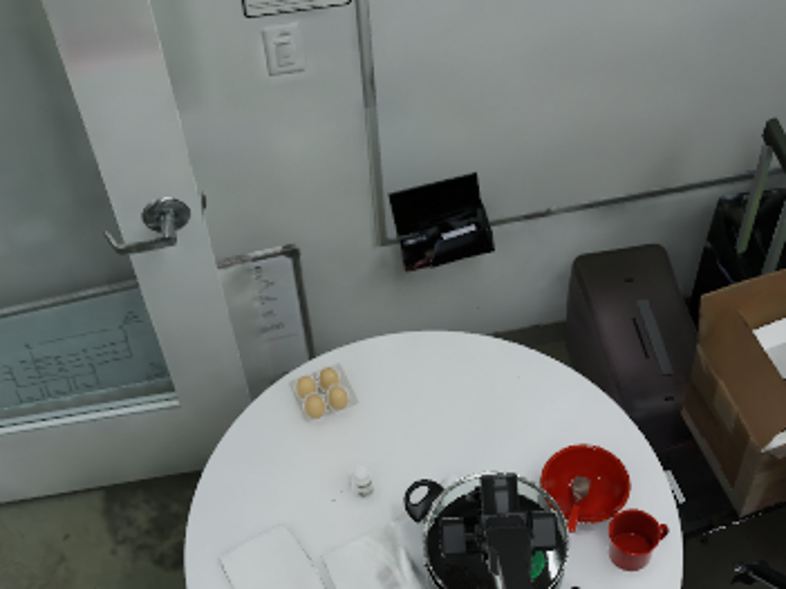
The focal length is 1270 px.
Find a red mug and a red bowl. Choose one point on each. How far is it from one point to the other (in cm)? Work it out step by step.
Red mug: at (628, 525), depth: about 226.7 cm
Red bowl: at (596, 502), depth: about 232.7 cm
Gap across the image: about 5.6 cm
Depth gap = 232.7 - 226.7 = 6.0 cm
Straight-line distance = sqrt(gap across the image^2 + depth gap^2) = sqrt(5.6^2 + 6.0^2) = 8.2 cm
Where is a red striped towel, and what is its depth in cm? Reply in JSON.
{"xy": [363, 574], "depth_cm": 227.2}
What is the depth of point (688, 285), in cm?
329.3
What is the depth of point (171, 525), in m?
3.156
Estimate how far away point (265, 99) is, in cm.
252.4
